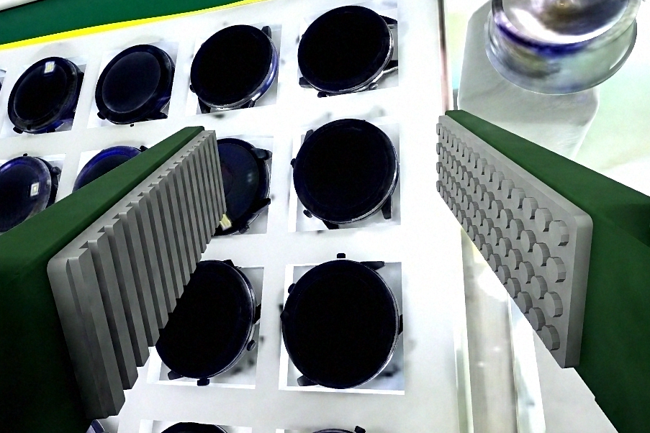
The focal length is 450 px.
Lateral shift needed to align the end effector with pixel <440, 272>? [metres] right: 0.044
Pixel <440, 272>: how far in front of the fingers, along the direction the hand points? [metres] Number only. 0.047
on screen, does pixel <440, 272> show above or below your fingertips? below
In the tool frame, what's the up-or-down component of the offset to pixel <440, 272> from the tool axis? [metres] down: 0.063
